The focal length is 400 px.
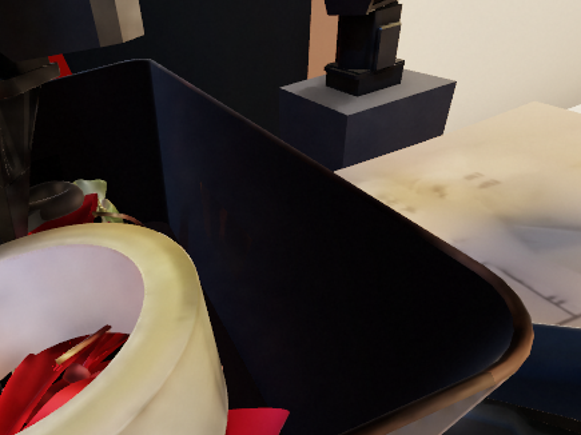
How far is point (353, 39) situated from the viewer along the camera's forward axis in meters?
0.510

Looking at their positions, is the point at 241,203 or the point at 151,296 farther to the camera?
the point at 241,203

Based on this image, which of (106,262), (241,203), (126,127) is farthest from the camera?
(126,127)

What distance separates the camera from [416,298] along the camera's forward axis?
95 mm

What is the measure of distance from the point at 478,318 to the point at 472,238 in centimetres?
21.5

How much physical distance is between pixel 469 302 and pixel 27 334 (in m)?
0.139

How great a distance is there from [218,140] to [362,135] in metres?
0.343

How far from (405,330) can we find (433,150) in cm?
31.5

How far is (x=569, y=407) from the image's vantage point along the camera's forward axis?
0.151 m

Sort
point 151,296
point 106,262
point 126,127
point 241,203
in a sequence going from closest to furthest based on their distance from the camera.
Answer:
point 151,296
point 106,262
point 241,203
point 126,127

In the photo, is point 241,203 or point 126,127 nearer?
point 241,203

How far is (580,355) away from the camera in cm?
14.9

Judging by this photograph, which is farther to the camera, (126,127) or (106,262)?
(126,127)

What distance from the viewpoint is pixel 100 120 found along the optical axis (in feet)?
0.837

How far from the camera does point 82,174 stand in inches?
10.21

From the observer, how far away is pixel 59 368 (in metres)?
0.135

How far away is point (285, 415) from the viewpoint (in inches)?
4.72

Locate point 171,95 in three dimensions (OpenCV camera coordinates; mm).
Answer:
(-70, -65, 223)

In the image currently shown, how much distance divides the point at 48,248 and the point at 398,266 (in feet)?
0.347

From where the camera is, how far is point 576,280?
0.253 meters

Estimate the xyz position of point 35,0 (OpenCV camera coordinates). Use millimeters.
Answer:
(-69, -57, 103)

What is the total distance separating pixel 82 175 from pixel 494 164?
0.307 m

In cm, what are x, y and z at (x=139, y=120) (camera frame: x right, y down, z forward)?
(-10.7, -6.4, 26.7)
